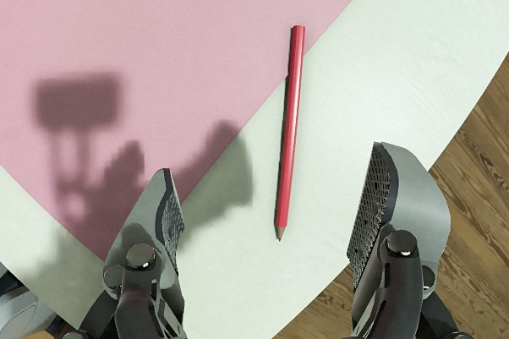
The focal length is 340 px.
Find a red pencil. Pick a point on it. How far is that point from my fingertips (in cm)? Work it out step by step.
Where the fingertips would meet: pixel (268, 168), depth ≈ 13.3 cm
Red pencil: pixel (295, 81), depth ≈ 22.4 cm
Ahead = object depth − fingertip depth = 22.4 − 13.3 = 9.1 cm
Right of the fingertips ≈ 2.2 cm
Down from the fingertips ≈ -5.6 cm
Total distance = √(ahead² + right² + down²) = √(9.1² + 2.2² + (-5.6)²) = 10.9 cm
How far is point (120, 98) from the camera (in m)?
0.23
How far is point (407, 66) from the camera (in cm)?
23.4
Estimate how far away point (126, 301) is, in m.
0.07
